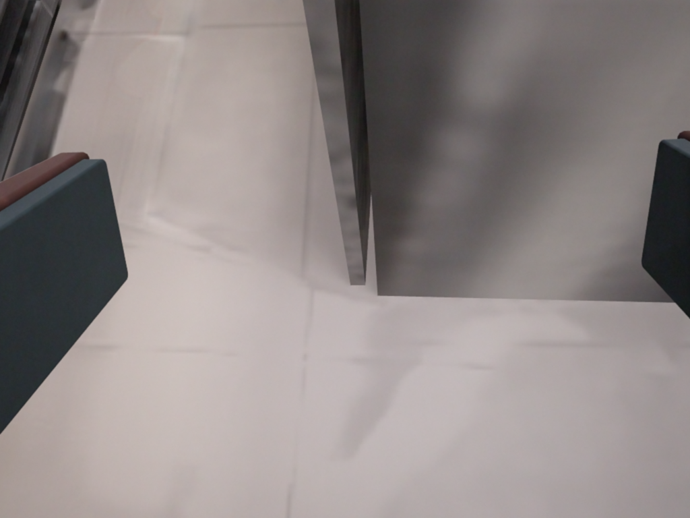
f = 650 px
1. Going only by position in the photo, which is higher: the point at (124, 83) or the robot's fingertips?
the point at (124, 83)
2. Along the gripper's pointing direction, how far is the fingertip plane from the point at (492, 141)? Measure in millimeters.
~410 mm
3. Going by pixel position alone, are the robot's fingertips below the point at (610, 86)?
yes
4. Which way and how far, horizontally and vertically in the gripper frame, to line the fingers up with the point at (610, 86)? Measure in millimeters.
right by 162 mm, down by 38 mm
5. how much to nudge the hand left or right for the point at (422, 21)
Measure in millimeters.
right by 29 mm
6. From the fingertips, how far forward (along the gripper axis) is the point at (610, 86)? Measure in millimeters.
~360 mm
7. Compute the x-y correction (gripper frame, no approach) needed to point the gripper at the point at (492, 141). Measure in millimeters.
right by 94 mm, down by 89 mm
